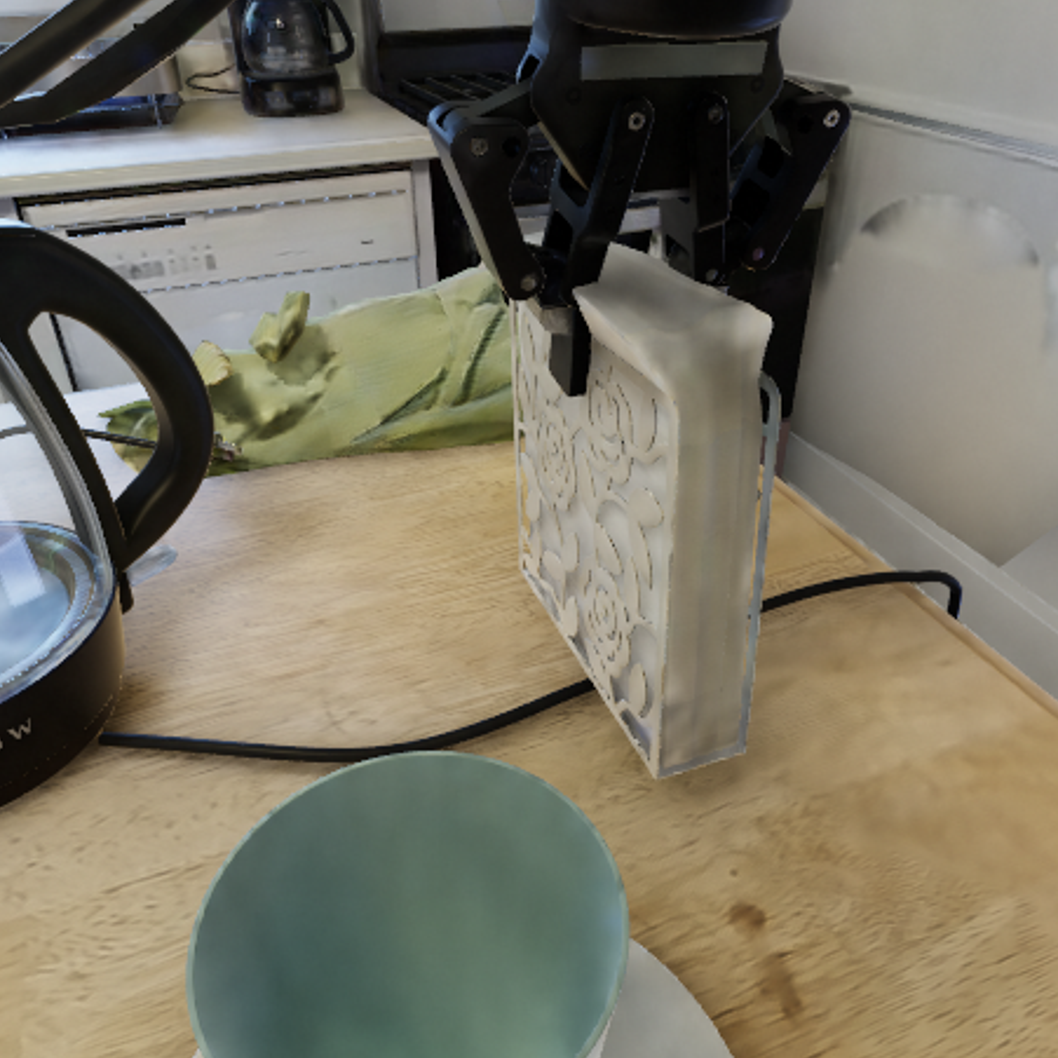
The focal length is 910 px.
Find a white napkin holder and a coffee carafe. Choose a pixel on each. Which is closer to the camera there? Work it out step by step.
White napkin holder: at (597, 601), depth ~ 36.8 cm
Coffee carafe: at (268, 15), depth ~ 164.7 cm
Compare the depths: 36.8 < 164.7
Closer to the camera: white napkin holder
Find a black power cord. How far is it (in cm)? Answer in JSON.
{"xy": [289, 756], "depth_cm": 38.0}
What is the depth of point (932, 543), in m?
1.86
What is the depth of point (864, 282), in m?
1.90
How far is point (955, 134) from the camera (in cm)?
160.3
